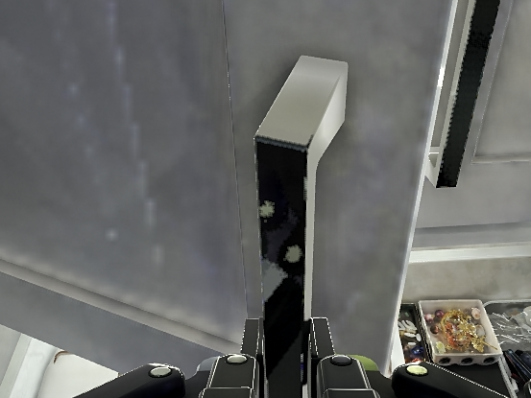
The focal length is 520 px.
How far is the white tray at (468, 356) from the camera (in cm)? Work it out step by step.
Actual span ≈ 11.2 cm
Edge pixels: (424, 332), (494, 332)
Span in the image = 494 − 424 = 70 px
Distance from the camera = focal length × actual span ÷ span in the image = 520 × 11.2 ÷ 70 = 83.2 cm
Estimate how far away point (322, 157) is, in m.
0.151
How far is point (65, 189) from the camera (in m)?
0.223
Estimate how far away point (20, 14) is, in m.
0.176
